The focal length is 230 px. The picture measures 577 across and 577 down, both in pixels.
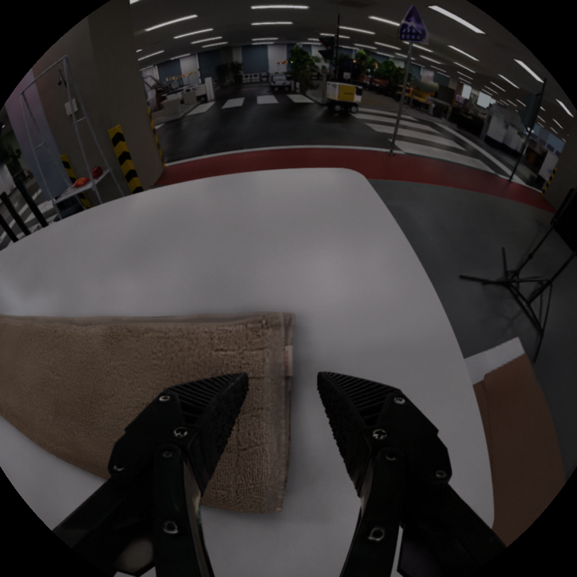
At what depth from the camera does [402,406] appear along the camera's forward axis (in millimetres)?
74

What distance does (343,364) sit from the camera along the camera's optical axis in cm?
18.9

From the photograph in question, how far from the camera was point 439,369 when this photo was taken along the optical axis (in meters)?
0.180

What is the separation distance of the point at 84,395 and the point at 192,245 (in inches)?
8.48

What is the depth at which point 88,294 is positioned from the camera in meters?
0.229

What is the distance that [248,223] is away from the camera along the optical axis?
0.293 meters

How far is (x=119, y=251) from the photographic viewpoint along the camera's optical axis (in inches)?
10.71

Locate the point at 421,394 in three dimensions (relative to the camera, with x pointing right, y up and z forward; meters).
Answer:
(0.118, -0.093, 0.169)

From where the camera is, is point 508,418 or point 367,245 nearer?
point 367,245

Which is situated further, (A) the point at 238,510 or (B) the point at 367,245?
(B) the point at 367,245

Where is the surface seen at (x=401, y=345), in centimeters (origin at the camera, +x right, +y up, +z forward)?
(10.6, -5.3, 19.7)

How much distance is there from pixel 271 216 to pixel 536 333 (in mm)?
1922

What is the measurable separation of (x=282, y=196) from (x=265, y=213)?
47 mm

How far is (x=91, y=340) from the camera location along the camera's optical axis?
185mm

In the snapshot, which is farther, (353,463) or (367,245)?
(367,245)

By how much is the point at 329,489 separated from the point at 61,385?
0.281m

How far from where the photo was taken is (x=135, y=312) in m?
0.217
